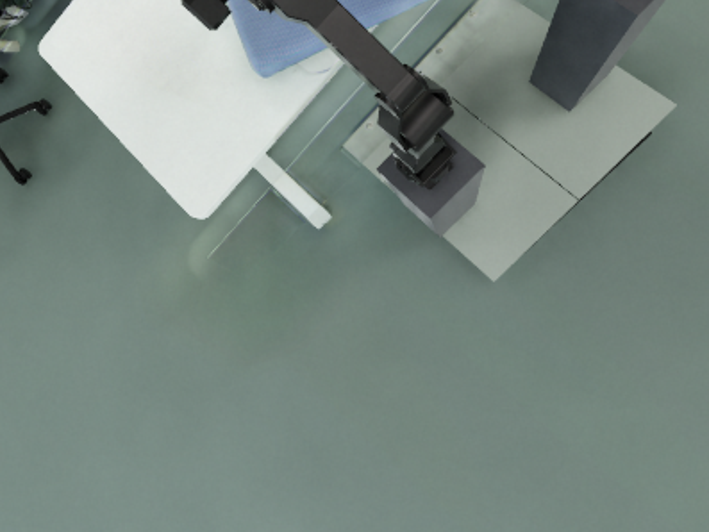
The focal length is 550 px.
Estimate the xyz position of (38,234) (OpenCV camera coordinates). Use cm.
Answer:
(-125.0, -11.5, 200.3)

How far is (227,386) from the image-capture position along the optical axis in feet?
6.13

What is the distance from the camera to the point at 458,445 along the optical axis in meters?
1.75

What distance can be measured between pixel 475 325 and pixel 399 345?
22.8 cm

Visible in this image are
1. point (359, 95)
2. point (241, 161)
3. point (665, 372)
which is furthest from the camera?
point (359, 95)

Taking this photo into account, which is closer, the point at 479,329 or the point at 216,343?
the point at 479,329

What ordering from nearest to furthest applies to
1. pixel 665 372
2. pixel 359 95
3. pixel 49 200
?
pixel 665 372
pixel 359 95
pixel 49 200

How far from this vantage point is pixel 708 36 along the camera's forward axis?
5.391 ft

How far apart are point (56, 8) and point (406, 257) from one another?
5.730 ft

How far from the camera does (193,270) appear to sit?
6.204 feet

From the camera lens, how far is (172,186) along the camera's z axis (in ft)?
3.43

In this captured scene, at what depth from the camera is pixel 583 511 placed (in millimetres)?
1705

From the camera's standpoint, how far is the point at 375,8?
0.93m

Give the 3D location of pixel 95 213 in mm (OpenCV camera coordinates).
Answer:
(-988, -196, 1960)

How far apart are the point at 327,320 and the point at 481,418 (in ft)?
1.65

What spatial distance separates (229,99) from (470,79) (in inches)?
36.24

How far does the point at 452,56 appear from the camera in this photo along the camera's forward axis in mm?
1705

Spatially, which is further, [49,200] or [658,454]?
[49,200]

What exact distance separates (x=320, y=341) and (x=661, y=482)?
3.036 ft

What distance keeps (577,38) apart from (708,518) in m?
1.22

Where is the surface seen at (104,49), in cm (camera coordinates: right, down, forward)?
(-54.4, -47.1, 107.6)

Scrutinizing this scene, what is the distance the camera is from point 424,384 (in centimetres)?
176.7
